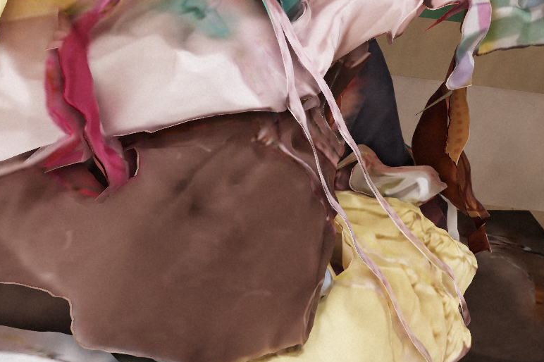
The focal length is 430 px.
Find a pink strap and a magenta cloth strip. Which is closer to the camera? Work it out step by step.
Pink strap: pixel (299, 115), depth ≈ 30.7 cm
Magenta cloth strip: pixel (82, 102), depth ≈ 25.1 cm
Comparison: 25.1 < 30.7
Closer to the camera: magenta cloth strip
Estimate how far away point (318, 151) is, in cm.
35.5
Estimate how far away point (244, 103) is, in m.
0.299
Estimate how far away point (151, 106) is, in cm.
27.6
